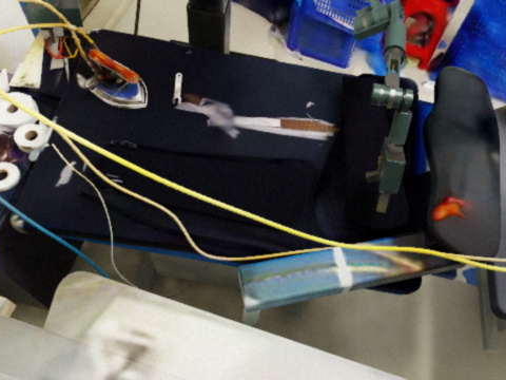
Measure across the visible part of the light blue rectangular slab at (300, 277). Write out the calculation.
True size: about 25.5 cm
Edges: (241, 289), (339, 270)
Apparent size = sqrt((339 - 241)^2 + (289 - 270)^2) = 100 px
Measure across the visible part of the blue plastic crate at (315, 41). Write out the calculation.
True size: about 38.4 cm
Edges: (289, 22), (354, 48)
Apparent size = sqrt((354 - 289)^2 + (48 - 22)^2) = 70 px
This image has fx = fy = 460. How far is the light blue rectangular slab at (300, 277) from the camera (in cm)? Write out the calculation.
Distance from the camera = focal length * true size / apparent size = 460 * 25.5 / 100 = 117.3 cm
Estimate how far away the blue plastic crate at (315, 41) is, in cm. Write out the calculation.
Distance from the camera = focal length * true size / apparent size = 460 * 38.4 / 70 = 252.3 cm
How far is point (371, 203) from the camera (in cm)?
130.5
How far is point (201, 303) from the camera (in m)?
1.915
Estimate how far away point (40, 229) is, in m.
1.215
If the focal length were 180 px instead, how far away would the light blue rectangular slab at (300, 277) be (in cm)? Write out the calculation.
Distance from the camera = focal length * true size / apparent size = 180 * 25.5 / 100 = 45.9 cm
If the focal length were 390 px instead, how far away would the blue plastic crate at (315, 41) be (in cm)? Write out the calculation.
Distance from the camera = focal length * true size / apparent size = 390 * 38.4 / 70 = 213.9 cm
